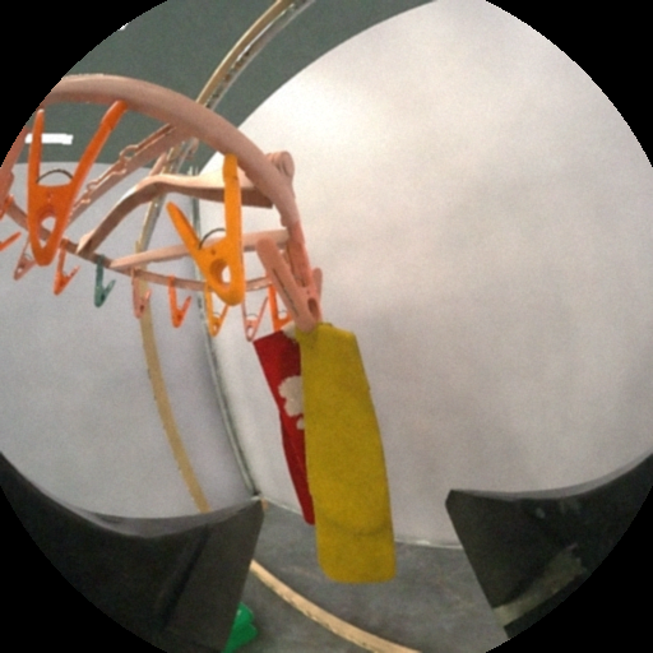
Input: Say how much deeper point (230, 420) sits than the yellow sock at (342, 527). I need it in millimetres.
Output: 394 mm
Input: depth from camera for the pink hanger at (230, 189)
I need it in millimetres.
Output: 87 mm
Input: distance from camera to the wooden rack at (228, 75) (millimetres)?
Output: 112 mm
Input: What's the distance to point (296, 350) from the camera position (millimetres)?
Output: 199 mm
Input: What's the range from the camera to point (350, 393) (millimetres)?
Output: 126 mm
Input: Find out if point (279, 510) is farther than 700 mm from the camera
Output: No
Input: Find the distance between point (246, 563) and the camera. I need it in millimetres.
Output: 60 mm
